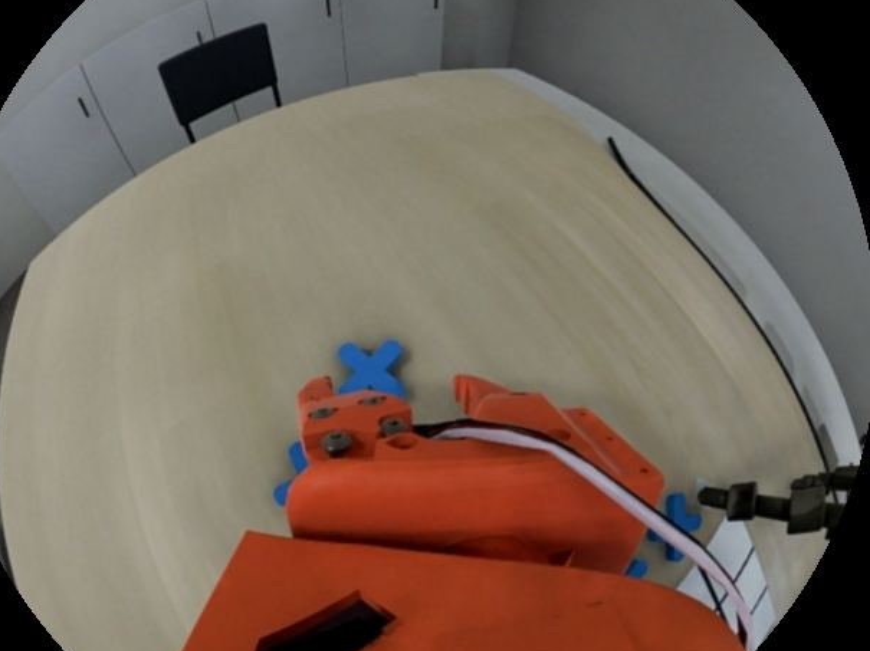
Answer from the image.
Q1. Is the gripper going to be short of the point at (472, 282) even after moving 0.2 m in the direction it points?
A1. no

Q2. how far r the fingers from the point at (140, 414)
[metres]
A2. 0.200

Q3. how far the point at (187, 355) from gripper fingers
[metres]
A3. 0.169

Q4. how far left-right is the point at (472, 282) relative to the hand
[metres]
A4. right: 0.040

